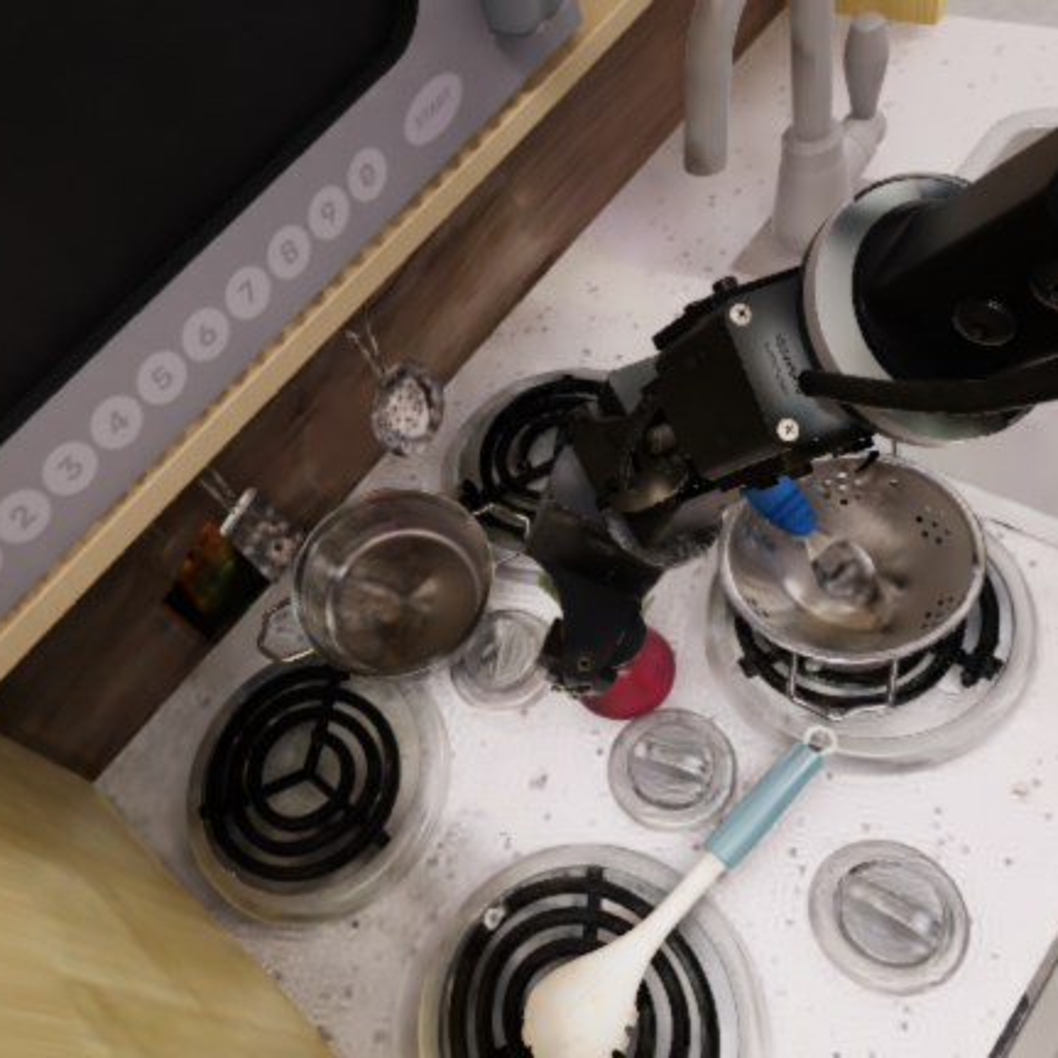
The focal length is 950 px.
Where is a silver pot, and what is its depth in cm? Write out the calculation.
Pixel: (420, 615)
Edge pixels: (294, 563), (489, 606)
Size in pixels = √((489 - 294)² + (606 - 563)²) = 200 px
Actual size ≈ 10.0 cm
Distance from the camera = focal length × actual size / size in pixels = 950 × 10.0 / 200 = 47.5 cm
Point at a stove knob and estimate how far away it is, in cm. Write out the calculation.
Pixel: (912, 909)
Edge pixels: (892, 862), (892, 969)
Size in pixels = 969 - 862 = 107 px
Actual size ≈ 3.7 cm
Distance from the camera = focal length × actual size / size in pixels = 950 × 3.7 / 107 = 32.9 cm
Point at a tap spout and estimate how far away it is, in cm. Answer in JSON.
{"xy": [706, 42], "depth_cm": 38.4}
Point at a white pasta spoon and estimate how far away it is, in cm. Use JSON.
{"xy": [581, 995], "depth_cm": 33.8}
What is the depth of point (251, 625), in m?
0.525
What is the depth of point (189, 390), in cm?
25.1
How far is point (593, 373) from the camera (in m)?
0.527
